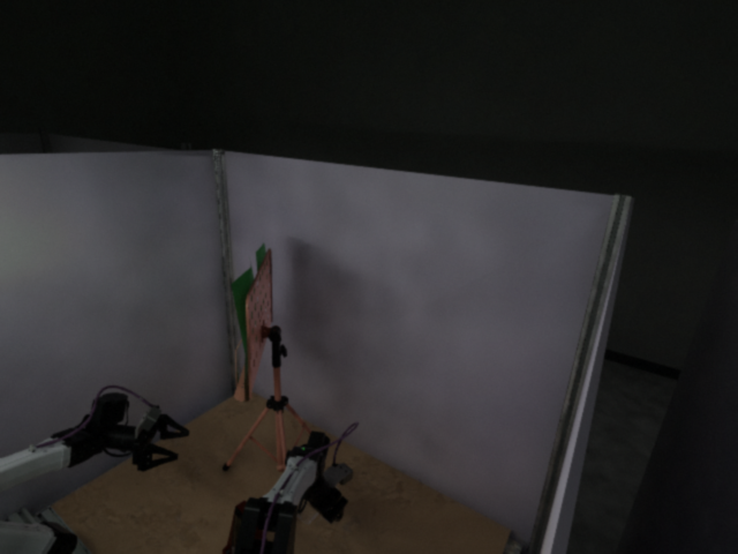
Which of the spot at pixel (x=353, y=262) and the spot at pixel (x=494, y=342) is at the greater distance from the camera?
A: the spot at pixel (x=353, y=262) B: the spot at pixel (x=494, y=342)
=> A
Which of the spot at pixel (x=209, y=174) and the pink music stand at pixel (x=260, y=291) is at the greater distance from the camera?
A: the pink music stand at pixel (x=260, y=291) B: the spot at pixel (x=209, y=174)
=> B
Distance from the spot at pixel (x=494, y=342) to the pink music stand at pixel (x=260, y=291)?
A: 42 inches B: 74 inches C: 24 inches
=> C
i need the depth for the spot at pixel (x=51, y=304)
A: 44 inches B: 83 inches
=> A
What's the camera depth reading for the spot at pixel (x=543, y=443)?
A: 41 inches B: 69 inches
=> A
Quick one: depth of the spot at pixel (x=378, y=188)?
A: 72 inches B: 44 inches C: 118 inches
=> B
